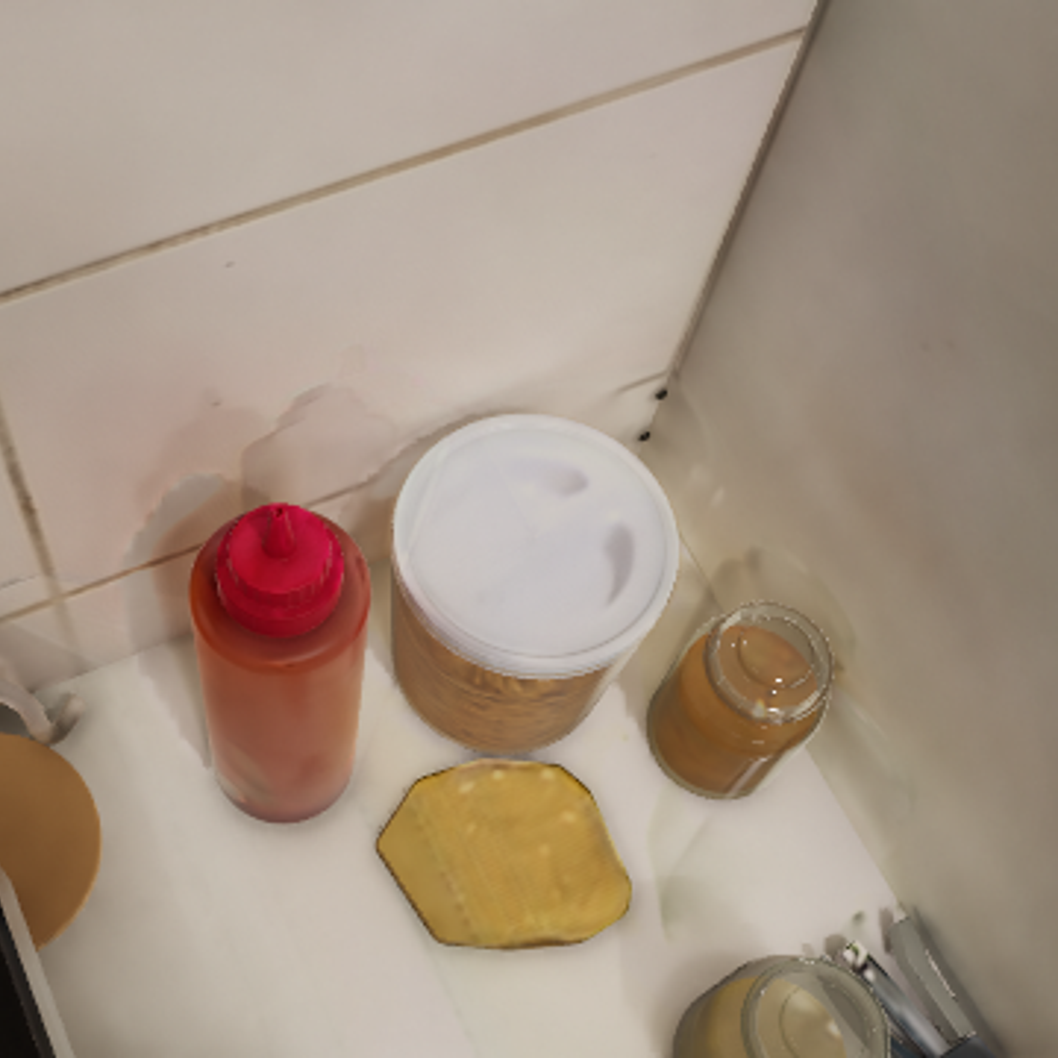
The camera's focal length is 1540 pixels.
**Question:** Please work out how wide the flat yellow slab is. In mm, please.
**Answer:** 118 millimetres

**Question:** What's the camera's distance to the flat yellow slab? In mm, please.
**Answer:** 845 millimetres

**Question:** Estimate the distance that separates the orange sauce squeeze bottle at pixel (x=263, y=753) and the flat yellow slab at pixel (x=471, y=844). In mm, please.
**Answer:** 161 millimetres

